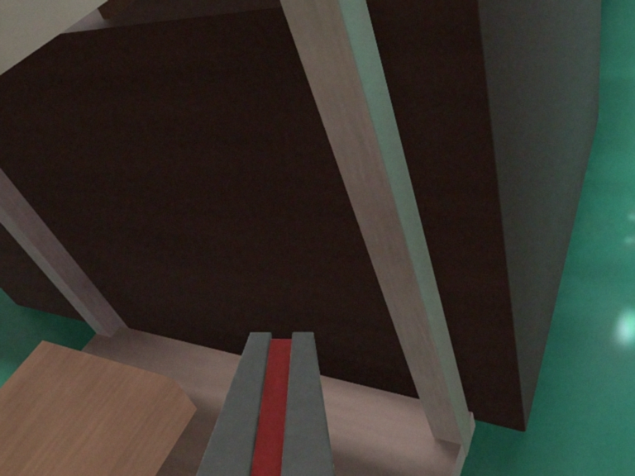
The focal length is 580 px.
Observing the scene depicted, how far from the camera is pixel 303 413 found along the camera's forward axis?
103 millimetres

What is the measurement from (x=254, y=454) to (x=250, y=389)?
0.054 ft

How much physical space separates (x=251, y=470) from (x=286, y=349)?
0.04m

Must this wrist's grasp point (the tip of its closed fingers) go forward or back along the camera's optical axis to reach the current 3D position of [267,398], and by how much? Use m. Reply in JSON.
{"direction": "back", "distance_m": 0.023}

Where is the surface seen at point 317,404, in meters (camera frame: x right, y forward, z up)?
(0.000, 0.105, -0.030)

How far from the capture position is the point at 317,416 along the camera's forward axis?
0.10 m

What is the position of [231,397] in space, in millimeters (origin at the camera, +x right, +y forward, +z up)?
(-16, 107, -29)

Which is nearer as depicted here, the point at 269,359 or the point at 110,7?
the point at 269,359

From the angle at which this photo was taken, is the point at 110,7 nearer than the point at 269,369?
No

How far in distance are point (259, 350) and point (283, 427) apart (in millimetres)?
24

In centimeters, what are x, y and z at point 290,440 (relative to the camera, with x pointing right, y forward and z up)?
(-0.4, 9.6, -3.3)

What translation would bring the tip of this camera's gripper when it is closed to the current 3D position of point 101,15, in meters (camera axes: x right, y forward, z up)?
(-0.234, 0.522, 0.282)

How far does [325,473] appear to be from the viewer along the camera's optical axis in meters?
0.09

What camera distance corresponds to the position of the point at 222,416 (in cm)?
10.2

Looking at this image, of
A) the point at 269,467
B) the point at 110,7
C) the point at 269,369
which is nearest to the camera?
the point at 269,467

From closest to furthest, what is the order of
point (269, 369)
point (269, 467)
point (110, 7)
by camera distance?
point (269, 467) < point (269, 369) < point (110, 7)

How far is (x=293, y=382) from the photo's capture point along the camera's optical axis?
111 mm

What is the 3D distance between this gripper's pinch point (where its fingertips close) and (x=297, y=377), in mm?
19

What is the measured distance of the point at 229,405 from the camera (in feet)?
0.34

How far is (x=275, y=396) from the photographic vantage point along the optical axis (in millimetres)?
109

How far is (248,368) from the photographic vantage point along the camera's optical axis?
0.379 ft

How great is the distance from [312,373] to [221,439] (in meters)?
0.02

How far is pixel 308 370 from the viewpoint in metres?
0.12

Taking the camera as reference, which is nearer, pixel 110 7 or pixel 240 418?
pixel 240 418
